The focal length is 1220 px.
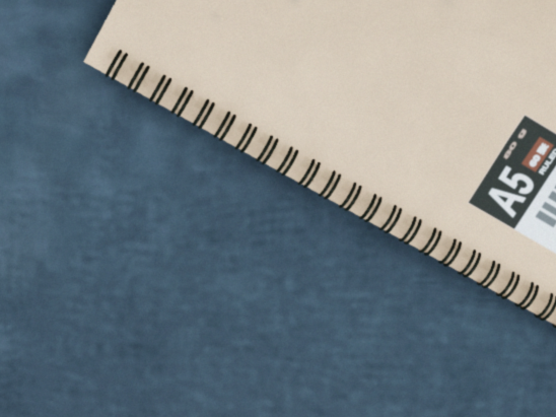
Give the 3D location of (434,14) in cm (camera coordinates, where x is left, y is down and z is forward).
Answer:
(-5.4, -6.7, 42.0)

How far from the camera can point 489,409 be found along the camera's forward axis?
1.536ft

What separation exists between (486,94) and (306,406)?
137mm

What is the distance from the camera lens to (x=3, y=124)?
1.436ft

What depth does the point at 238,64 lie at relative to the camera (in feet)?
1.396

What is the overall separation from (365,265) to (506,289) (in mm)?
53

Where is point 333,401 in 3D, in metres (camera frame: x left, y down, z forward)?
(-0.021, 0.074, 0.466)

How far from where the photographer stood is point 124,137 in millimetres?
440

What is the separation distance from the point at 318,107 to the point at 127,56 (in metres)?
0.068

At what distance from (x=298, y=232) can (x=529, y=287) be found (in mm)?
87

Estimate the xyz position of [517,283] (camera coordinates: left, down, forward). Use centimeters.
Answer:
(-8.8, 2.7, 44.4)

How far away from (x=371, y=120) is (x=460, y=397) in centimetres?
11.6

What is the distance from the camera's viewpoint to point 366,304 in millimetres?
457

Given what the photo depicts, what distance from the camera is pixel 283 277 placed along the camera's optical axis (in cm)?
45.4

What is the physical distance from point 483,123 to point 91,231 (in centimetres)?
14.6

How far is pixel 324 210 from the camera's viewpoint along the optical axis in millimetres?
448

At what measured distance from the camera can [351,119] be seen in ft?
1.412

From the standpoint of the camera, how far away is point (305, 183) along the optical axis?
1.434 feet
